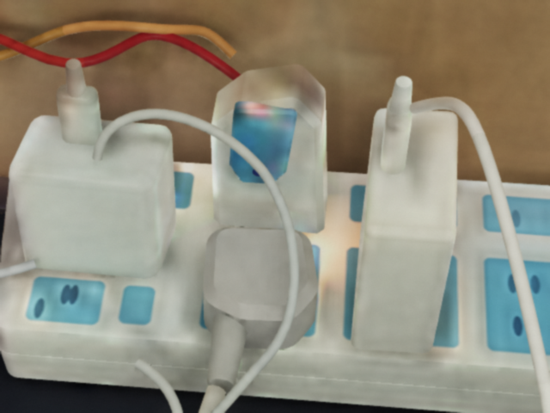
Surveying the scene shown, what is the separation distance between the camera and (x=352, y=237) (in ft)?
1.282

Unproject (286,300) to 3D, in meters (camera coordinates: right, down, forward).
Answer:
(0.003, 0.026, 0.354)

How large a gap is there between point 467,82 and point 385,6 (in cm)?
3.8

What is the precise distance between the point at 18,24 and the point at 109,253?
7.9 centimetres

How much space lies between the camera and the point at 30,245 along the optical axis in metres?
0.371

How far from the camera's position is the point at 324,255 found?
0.386 m

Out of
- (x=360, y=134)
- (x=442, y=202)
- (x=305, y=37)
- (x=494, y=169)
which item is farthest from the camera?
(x=360, y=134)

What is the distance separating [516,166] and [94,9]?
143 mm

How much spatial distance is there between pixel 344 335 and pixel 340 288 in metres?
0.016

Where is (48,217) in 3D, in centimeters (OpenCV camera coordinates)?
(-6.3, 0.3, 36.0)

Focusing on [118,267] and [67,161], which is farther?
[118,267]

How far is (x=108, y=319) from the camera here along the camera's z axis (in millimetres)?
369

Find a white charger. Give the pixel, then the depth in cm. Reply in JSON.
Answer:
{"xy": [49, 190], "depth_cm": 35.1}

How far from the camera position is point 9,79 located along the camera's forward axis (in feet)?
1.354

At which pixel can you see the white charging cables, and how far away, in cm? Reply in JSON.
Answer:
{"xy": [268, 180], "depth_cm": 34.2}

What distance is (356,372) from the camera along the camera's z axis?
14.54 inches

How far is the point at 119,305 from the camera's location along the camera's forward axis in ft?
1.222

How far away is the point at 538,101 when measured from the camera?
398mm

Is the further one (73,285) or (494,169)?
(73,285)
